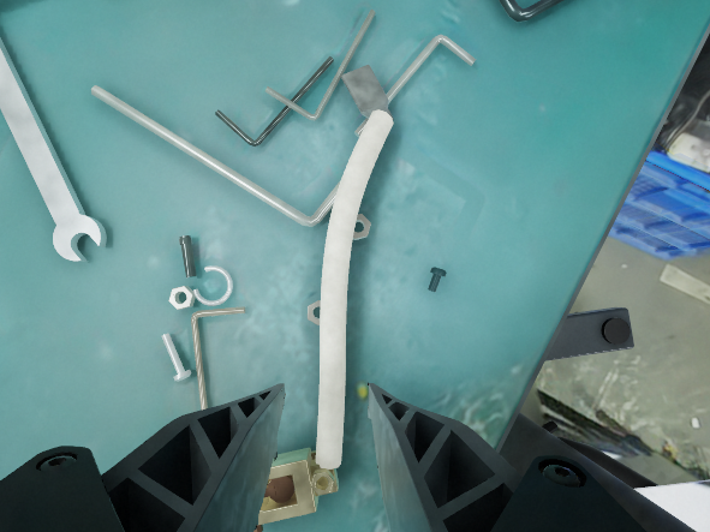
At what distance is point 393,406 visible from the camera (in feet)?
0.311

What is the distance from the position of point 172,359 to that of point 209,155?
0.077 m

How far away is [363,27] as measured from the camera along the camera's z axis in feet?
0.484

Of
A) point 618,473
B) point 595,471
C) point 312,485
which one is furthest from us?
point 618,473

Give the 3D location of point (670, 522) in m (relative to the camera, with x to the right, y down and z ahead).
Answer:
(0.117, 0.095, 0.141)

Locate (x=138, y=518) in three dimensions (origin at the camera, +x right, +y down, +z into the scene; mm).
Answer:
(-34, 39, 57)

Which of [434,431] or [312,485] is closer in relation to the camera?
[434,431]

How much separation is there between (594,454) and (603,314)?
0.448 metres

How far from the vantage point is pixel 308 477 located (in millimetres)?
125

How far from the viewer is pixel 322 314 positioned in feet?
0.419

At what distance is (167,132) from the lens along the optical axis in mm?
140

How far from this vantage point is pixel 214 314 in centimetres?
13.8

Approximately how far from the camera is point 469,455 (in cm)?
7.0

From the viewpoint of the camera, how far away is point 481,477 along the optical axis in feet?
0.216

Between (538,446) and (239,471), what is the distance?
0.685ft

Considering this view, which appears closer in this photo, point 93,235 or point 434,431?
point 434,431

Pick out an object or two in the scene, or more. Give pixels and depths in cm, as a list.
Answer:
- silver open end wrench [21,112]: 13.8 cm
- open ring [230,287]: 13.9 cm
- long silver hex key [132,115]: 14.0 cm
- beige hex key [206,314]: 13.7 cm
- brass block [302,491]: 12.4 cm
